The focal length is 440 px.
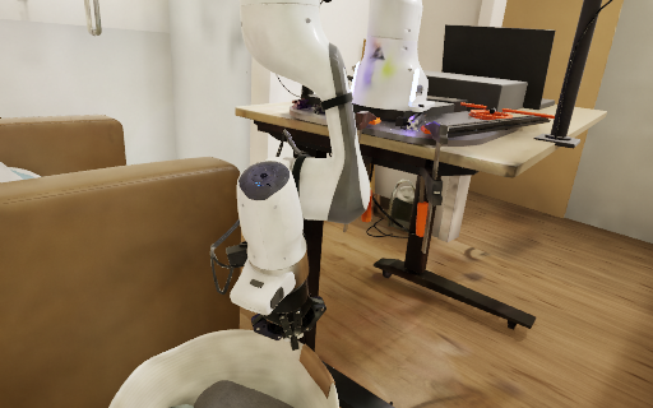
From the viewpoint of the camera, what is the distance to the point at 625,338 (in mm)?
1678

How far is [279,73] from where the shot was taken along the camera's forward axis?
606 millimetres

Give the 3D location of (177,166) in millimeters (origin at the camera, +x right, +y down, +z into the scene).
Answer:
(-316, -80, 931)

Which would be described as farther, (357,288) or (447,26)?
(357,288)

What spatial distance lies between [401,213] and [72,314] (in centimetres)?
187.6

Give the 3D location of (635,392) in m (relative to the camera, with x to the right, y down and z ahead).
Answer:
(0.991, 0.603, 1.404)

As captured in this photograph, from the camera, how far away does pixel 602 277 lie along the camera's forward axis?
84.68 inches

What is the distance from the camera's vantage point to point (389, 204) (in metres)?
2.483

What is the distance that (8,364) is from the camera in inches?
30.04

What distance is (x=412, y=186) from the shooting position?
2353 mm

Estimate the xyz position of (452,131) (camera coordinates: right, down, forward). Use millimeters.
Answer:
(241, -138, 840)

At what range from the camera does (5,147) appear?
122.4 cm

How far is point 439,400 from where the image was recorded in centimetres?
129.9

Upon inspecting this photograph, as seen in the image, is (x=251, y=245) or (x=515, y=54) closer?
(x=251, y=245)

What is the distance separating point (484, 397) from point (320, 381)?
72.6cm

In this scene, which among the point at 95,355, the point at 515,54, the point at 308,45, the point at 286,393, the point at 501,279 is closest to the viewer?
the point at 308,45

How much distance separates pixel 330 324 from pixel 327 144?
861 millimetres

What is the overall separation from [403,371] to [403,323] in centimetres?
26.7

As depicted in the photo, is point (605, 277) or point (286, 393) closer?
point (286, 393)

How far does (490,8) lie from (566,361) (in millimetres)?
1515

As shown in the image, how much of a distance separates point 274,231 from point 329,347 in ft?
3.344

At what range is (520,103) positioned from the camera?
4.791ft

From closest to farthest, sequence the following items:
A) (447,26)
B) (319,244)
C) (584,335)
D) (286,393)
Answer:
1. (286,393)
2. (319,244)
3. (447,26)
4. (584,335)
